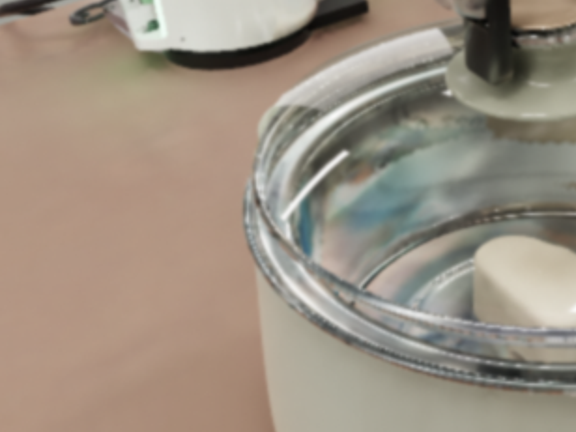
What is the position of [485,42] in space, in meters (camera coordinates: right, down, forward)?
(0.069, -0.060, 0.346)

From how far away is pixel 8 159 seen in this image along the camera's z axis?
0.755 metres

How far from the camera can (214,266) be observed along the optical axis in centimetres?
60.6

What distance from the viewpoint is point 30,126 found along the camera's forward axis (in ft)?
2.617

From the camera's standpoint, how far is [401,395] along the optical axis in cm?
32.6

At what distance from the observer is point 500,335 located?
0.999ft

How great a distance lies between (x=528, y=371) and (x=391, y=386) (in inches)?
1.72

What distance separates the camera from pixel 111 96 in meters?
0.823

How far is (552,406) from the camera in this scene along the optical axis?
0.303 m

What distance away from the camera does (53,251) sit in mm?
644

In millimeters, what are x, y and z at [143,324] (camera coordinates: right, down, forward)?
(-80, 60, 570)

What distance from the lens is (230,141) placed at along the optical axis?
731 millimetres

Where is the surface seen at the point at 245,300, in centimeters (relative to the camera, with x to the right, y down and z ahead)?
(-2.4, 4.7, 57.5)
